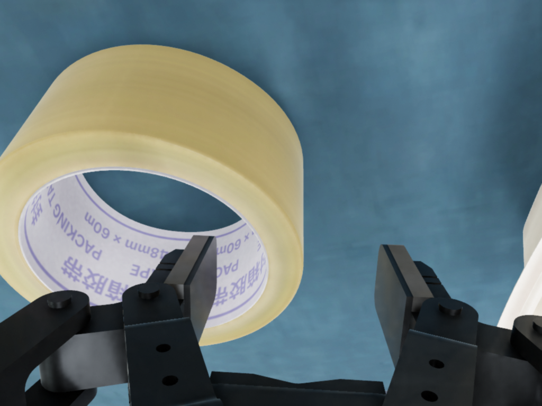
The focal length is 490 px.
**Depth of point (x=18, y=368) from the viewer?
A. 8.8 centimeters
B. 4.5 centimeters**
A

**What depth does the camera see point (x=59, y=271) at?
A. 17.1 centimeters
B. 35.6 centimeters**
A

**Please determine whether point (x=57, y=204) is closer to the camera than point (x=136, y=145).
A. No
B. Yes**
A

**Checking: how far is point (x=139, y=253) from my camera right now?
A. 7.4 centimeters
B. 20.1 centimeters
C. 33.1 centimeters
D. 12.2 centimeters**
B

